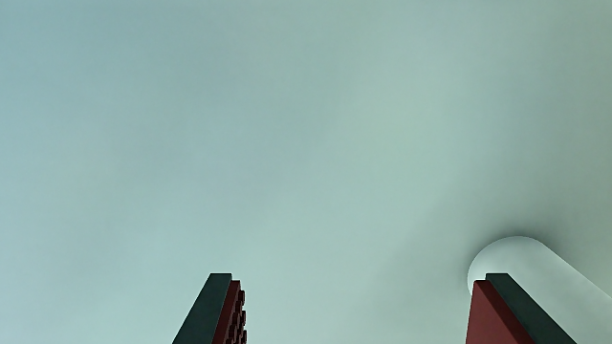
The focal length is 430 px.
Operator: What's the spatial distance between the surface at (397, 255) and the surface at (486, 171)?
Robot: approximately 5.9cm
Operator: What's the spatial distance between the surface at (427, 46) and the surface at (185, 276)?
Robot: approximately 16.2cm
Operator: What's the spatial distance between the surface at (226, 337) and the surface at (474, 275)?
Robot: approximately 16.8cm
Operator: Does the camera see the surface at (226, 337) from a shorter distance than the surface at (427, 46)? Reply YES or NO.
Robot: YES
Operator: The surface at (474, 275) is how far from the camera?
Robot: approximately 21.4cm
Operator: What distance is the surface at (486, 171) from the camera at?
Robot: approximately 20.6cm
